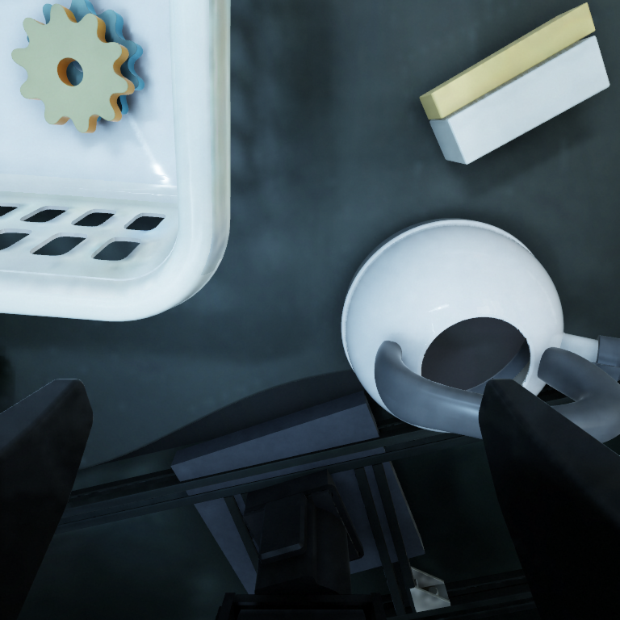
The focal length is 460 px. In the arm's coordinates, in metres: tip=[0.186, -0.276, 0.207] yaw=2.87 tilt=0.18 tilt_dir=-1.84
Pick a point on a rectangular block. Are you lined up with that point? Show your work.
Rectangular block: pixel (449, 94)
Where the gripper would land: (302, 216)
Offset right in the image ≈ 0.070 m
Offset up in the image ≈ 0.063 m
Image right, in the arm's axes = (cos(yaw), sin(yaw)) = (cos(2.87), sin(2.87)) = (-0.963, 0.268)
Image up, in the arm's axes = (-sin(yaw), cos(yaw)) = (-0.268, -0.963)
Move = offset right × image right + offset up × image up = 0.070 × (-0.963, 0.268) + 0.063 × (-0.268, -0.963) = (-0.084, -0.042) m
Target = tip + move = (0.186, -0.276) + (-0.084, -0.042) = (0.102, -0.318) m
Distance to move = √((-0.084)² + (-0.042)²) = 0.094 m
Lined up (within 0.02 m)? 0.094 ≥ 0.02, so no
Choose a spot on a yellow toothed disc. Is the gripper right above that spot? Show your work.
Yellow toothed disc: pixel (86, 34)
Where the gripper would land: (302, 216)
Offset right in the image ≈ -0.098 m
Offset up in the image ≈ 0.087 m
Image right, in the arm's axes = (cos(yaw), sin(yaw)) = (cos(2.87), sin(2.87)) = (-0.963, 0.268)
Image up, in the arm's axes = (-sin(yaw), cos(yaw)) = (-0.268, -0.963)
Move = offset right × image right + offset up × image up = -0.098 × (-0.963, 0.268) + 0.087 × (-0.268, -0.963) = (0.071, -0.110) m
Target = tip + move = (0.186, -0.276) + (0.071, -0.110) = (0.257, -0.386) m
Distance to move = √(0.071² + (-0.110)²) = 0.131 m
Lined up (within 0.02 m)? 0.131 ≥ 0.02, so no
